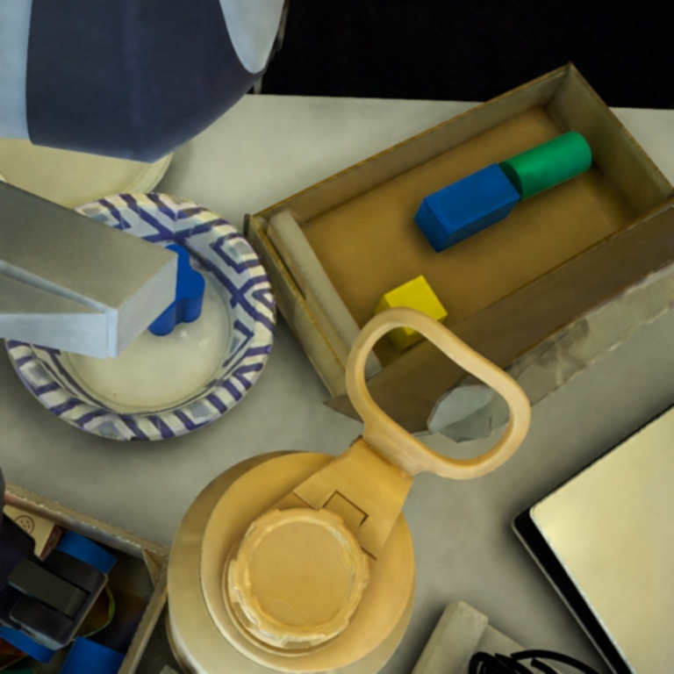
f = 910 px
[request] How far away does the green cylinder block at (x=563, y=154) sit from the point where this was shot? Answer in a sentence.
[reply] That's 60.9 centimeters.
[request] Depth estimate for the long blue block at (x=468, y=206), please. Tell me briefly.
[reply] Somewhere near 58.3 centimeters.
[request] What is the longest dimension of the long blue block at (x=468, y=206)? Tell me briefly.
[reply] Best guess, 6.5 centimeters.
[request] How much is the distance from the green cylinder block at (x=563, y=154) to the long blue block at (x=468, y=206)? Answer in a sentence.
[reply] It's about 8.2 centimeters.
